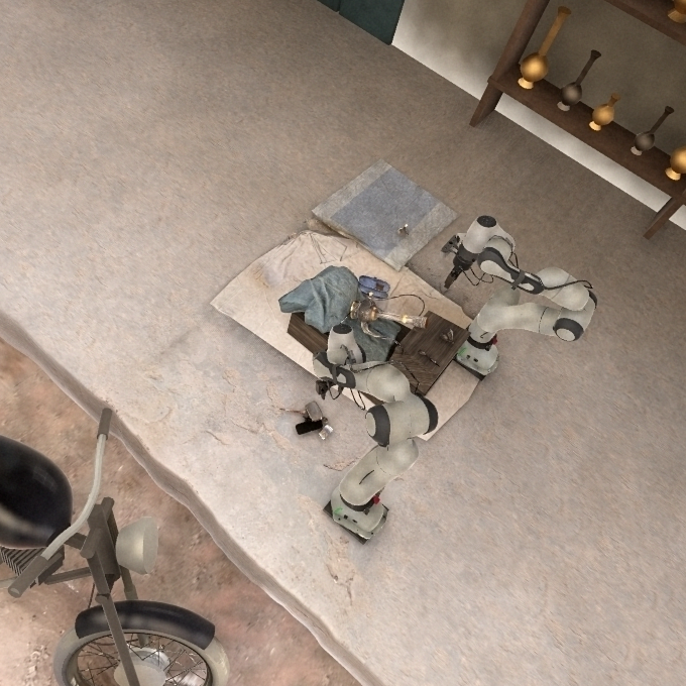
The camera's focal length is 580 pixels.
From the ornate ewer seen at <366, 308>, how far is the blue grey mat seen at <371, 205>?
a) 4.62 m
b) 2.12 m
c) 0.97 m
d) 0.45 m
c
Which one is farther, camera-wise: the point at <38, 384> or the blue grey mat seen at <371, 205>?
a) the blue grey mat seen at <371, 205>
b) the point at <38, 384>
a
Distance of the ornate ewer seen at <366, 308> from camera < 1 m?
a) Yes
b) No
b
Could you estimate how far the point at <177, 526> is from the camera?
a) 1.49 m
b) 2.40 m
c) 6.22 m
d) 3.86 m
b
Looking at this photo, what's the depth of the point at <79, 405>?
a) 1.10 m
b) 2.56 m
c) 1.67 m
b
